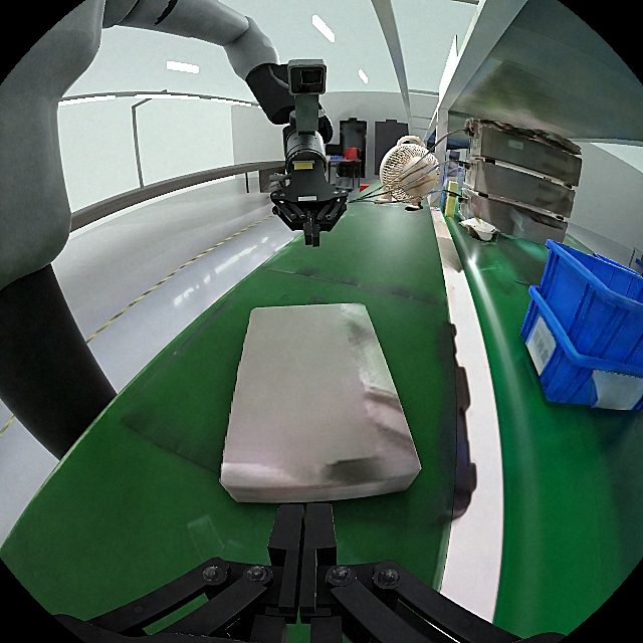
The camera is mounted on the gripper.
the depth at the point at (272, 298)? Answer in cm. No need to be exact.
Roughly 35 cm from the viewpoint.
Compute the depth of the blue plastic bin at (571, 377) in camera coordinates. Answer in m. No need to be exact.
About 0.17 m from the camera.
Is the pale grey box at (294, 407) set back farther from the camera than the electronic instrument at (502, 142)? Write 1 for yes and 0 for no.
0
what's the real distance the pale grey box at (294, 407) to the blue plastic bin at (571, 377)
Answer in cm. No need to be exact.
It's about 24 cm.
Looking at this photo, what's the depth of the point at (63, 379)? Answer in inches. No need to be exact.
Depth: 7 in.
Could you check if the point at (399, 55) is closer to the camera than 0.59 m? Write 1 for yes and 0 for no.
0
